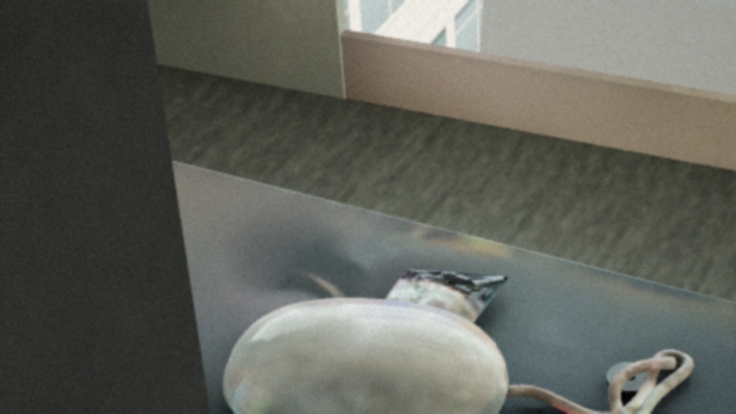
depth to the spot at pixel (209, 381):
54.8 centimeters
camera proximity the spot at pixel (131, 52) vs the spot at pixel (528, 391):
the spot at pixel (131, 52)
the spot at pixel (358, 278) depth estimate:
58.8 centimeters
